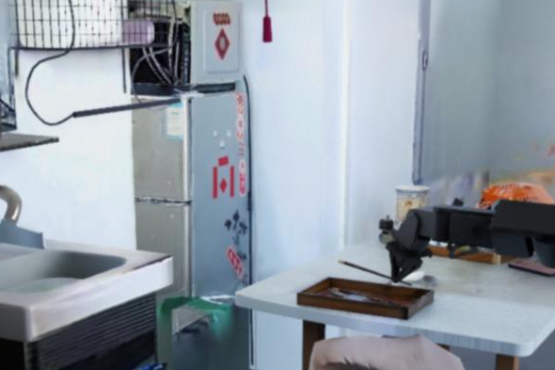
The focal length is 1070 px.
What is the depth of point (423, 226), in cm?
238.4
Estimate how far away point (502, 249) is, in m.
2.30
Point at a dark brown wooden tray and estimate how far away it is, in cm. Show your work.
Pixel: (412, 302)
Endpoints: (302, 289), (426, 305)
Size in pixels = √((426 − 302)² + (305 − 289)²) = 125 px
True size ≈ 30.1 cm
Distance from the camera = focal length × true size ÷ size in pixels = 1070 × 30.1 ÷ 125 = 257.7 cm
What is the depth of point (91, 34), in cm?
207.2
